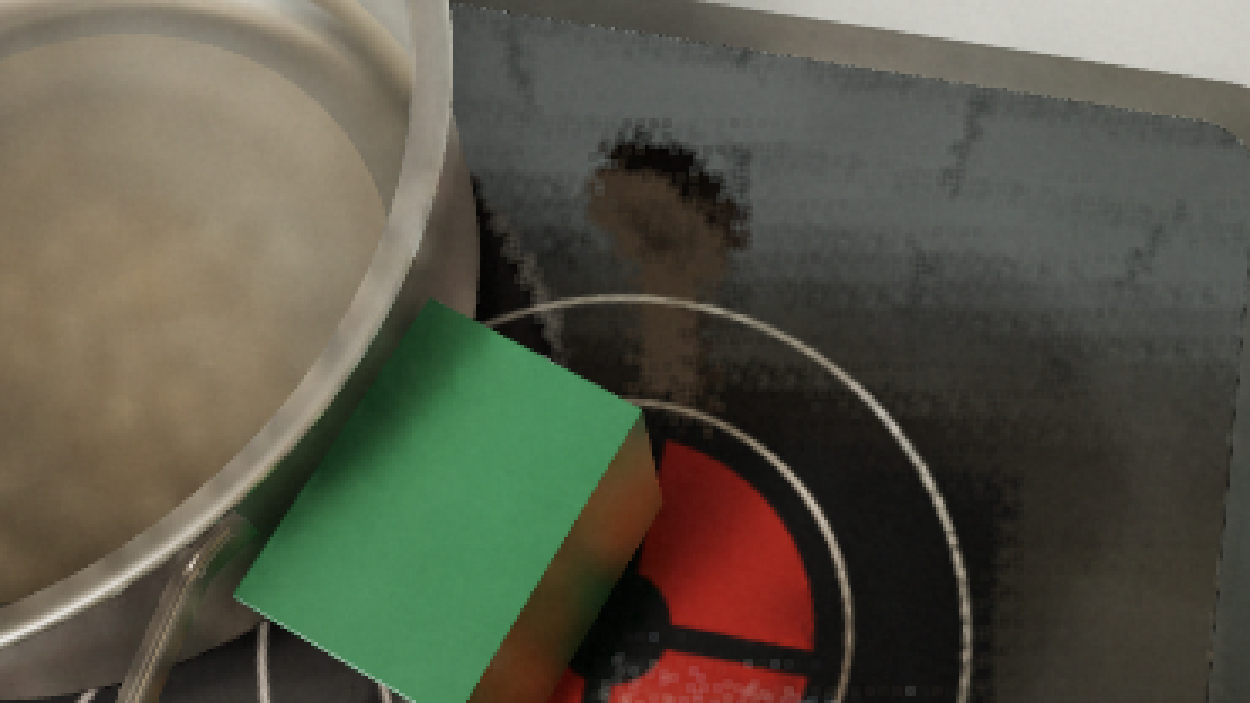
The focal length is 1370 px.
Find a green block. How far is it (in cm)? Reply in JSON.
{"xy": [457, 481], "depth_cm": 14.2}
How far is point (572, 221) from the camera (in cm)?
19.2
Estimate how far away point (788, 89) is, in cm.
19.6
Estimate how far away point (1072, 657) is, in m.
0.173
